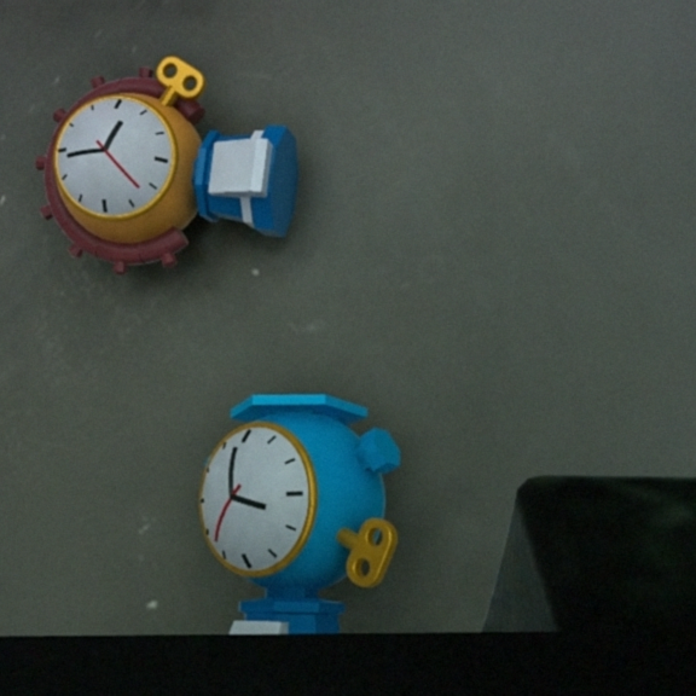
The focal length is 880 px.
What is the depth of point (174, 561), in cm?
18.4
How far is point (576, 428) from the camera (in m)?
0.16
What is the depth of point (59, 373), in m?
0.20
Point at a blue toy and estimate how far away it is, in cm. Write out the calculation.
Position in the image: (277, 511)
Opposite edges: (199, 514), (384, 514)
Apparent span = 384 - 199 = 185 px
Actual span: about 2.9 cm
Distance = focal length * actual span / apparent span = 880 * 2.9 / 185 = 13.8 cm
